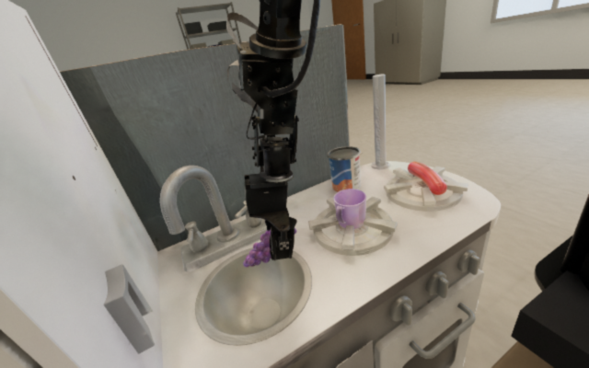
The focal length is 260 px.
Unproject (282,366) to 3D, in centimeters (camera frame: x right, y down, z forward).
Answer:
(-1.3, 19.3, 27.1)

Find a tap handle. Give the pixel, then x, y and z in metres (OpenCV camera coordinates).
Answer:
(199, 239), at (-0.153, 0.090, 0.413)

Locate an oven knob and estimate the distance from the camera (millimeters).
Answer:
(439, 281), 362 millimeters

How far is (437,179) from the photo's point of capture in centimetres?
43.7

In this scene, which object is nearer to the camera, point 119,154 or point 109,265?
point 109,265

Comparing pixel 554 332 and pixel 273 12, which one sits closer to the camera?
pixel 554 332

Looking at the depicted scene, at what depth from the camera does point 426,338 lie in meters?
0.41

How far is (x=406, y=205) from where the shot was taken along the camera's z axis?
45.2cm

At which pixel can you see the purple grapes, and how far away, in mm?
[252, 258], 333 mm

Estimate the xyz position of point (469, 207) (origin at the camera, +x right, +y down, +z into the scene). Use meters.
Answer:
(0.292, 0.039, 0.427)

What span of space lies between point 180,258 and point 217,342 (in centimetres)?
18.9

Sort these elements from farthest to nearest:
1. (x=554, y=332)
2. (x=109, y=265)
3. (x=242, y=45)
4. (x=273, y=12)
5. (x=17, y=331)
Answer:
(x=109, y=265) > (x=242, y=45) > (x=273, y=12) > (x=17, y=331) > (x=554, y=332)

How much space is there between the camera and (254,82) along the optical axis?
0.23 meters

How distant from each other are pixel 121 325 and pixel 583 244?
31.1cm

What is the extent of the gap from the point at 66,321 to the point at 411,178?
1.682 feet

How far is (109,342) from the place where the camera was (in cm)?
19.7

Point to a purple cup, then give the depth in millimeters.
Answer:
(356, 201), 430 millimeters

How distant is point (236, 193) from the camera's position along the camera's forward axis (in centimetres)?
56.1

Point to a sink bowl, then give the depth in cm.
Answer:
(256, 304), 39.7 cm

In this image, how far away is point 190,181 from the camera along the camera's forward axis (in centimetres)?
50.3

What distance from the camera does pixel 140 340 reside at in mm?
232

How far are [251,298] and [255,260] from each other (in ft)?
0.36

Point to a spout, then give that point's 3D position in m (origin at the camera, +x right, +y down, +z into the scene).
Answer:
(171,212), at (-0.160, 0.037, 0.334)
